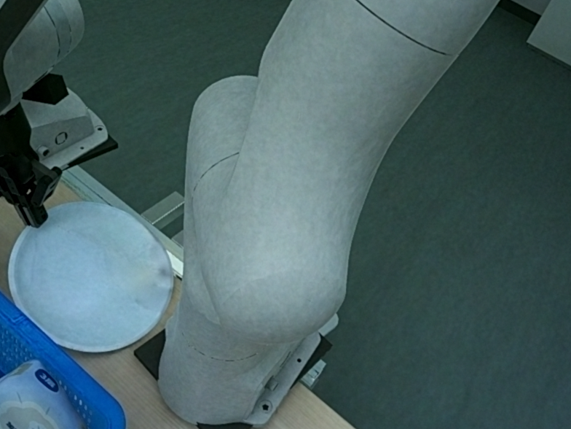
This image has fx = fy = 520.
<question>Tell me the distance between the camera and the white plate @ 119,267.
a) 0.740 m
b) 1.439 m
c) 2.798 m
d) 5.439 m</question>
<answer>a</answer>
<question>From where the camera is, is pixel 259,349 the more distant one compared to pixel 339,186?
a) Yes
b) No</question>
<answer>a</answer>
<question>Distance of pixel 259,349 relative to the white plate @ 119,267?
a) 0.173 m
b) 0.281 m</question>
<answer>b</answer>
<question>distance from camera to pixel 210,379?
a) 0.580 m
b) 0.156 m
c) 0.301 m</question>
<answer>a</answer>
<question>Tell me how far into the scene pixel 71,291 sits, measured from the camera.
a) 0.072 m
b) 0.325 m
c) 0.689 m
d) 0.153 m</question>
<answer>c</answer>
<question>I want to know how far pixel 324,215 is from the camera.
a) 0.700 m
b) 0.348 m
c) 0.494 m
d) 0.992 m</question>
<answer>b</answer>
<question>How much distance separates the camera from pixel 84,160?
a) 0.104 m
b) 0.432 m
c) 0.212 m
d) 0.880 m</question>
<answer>d</answer>
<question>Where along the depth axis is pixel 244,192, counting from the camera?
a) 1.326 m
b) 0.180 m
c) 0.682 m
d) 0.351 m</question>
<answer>d</answer>
